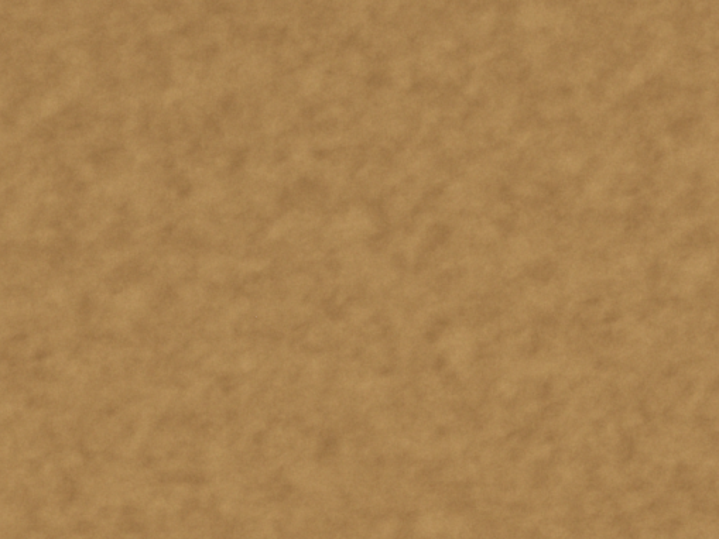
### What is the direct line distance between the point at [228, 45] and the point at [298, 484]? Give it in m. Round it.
Somewhere around 0.1 m.

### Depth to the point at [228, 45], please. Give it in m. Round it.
Around 1.2 m.

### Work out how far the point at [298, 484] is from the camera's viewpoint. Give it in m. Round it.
I'd estimate 1.2 m.

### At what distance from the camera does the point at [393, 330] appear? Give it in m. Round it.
I'd say 1.2 m.

